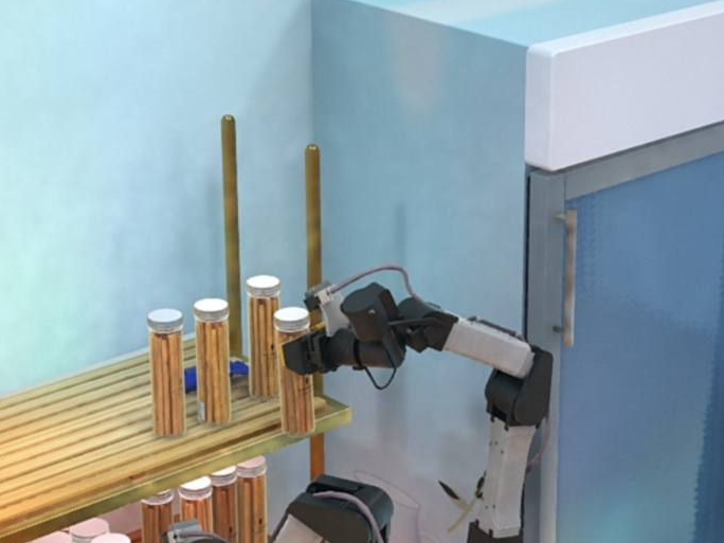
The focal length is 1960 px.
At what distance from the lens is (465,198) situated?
330.7cm

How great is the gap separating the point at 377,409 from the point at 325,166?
1.519 feet

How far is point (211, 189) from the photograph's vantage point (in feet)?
11.382

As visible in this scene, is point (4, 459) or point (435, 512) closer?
point (4, 459)

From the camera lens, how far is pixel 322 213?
3621 mm

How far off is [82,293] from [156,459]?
1.430ft

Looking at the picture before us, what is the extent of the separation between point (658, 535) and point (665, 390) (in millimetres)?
298

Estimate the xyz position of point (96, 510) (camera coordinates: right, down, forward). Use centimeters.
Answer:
(-39.8, 35.9, 294.4)

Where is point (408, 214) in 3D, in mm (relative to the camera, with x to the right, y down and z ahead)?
(81, -100, 3433)

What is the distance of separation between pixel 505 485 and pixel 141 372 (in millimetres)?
663

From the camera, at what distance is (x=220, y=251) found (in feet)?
11.558

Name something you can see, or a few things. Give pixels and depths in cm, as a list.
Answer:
- breadstick container (166, 383): 305.4 cm

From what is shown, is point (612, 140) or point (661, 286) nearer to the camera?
point (612, 140)

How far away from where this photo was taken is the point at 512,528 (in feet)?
10.367

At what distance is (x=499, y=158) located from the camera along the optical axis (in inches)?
126.68

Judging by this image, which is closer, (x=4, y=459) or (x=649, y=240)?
(x=4, y=459)

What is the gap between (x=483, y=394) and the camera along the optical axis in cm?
340.2

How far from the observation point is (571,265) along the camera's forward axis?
125.40 inches
